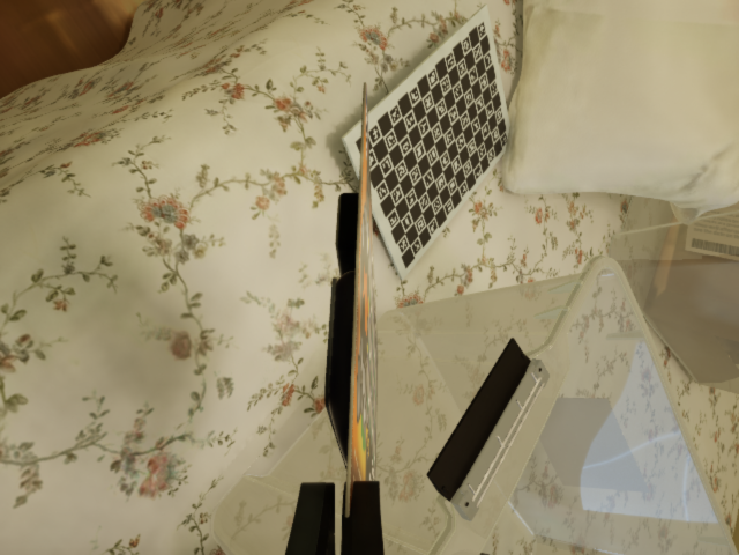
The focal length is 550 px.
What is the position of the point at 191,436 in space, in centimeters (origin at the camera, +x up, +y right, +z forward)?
(-13.9, -15.6, 48.4)

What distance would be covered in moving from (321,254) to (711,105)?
1.936 feet

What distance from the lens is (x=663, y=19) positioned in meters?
0.75

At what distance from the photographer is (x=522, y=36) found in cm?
85.5

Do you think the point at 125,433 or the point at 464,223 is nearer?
the point at 125,433

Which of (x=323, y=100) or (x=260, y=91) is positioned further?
(x=323, y=100)

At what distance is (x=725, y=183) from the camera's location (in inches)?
30.39

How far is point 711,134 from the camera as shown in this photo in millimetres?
755

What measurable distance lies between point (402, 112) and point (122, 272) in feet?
1.10

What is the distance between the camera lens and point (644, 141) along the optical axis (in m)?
0.74

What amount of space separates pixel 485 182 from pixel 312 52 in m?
0.31

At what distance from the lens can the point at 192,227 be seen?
484mm

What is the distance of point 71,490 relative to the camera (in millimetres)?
422

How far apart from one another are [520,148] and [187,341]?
1.737 feet

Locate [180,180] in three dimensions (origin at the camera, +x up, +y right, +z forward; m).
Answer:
(0.084, -0.165, 0.484)

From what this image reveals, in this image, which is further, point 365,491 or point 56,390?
point 56,390

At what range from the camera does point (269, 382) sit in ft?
1.76
